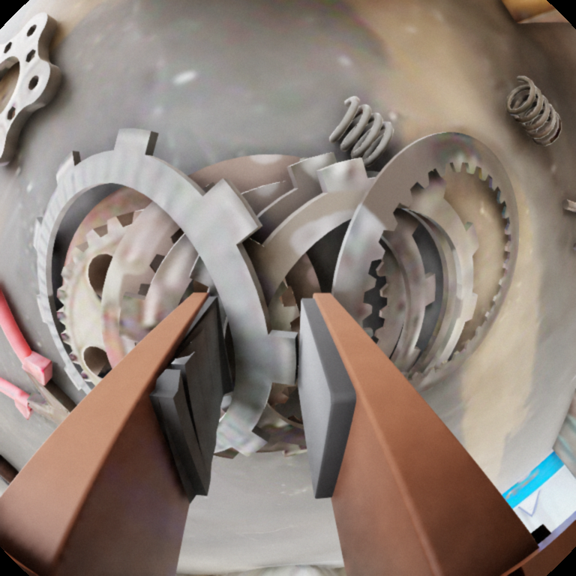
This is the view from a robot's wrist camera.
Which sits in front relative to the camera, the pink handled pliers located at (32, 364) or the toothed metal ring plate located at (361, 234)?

The toothed metal ring plate

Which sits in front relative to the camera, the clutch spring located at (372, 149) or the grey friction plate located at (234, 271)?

The grey friction plate

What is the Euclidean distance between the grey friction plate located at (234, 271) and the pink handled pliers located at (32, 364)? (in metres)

Around 0.13m

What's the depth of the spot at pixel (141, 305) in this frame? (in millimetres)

Around 63mm

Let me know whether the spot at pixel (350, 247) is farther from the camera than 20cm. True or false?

False

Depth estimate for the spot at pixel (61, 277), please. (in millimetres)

Around 86mm

